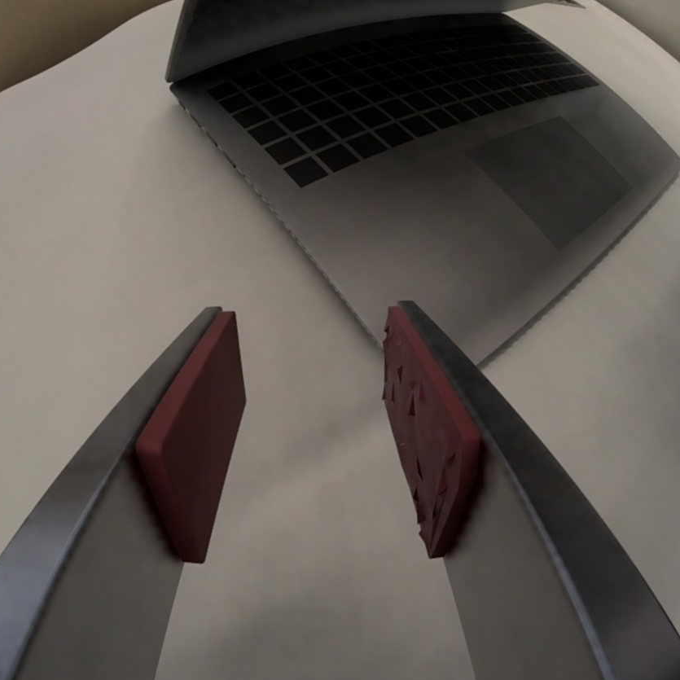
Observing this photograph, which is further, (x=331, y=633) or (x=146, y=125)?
(x=146, y=125)

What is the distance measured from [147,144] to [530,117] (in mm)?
247

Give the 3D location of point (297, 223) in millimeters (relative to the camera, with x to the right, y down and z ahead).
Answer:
(-18, -50, 156)

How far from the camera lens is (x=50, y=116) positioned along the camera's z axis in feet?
0.68

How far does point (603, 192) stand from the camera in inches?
7.27

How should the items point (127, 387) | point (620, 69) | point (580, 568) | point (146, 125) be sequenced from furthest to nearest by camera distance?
point (620, 69)
point (146, 125)
point (127, 387)
point (580, 568)

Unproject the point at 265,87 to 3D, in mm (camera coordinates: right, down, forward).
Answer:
(-42, -152, 189)

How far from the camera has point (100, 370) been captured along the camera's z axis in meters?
0.14

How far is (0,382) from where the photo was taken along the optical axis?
134 mm

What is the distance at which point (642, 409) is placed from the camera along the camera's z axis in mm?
149

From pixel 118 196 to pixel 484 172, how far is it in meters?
0.20

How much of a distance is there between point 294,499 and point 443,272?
0.11 metres

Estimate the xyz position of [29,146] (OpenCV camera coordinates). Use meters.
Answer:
(-0.235, -0.153, 0.194)

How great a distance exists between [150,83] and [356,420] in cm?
28.3

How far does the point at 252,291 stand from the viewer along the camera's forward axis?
6.19 inches

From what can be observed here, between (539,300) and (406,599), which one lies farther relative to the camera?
(539,300)

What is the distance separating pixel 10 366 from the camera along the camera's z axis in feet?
0.45

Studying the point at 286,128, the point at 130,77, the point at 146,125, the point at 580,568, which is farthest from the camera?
the point at 130,77

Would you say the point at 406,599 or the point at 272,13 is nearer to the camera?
the point at 406,599

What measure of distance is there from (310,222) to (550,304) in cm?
12.0

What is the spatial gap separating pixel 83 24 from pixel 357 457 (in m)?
0.55

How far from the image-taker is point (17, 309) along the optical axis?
14.8 centimetres

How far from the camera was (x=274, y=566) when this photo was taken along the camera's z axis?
0.392 feet
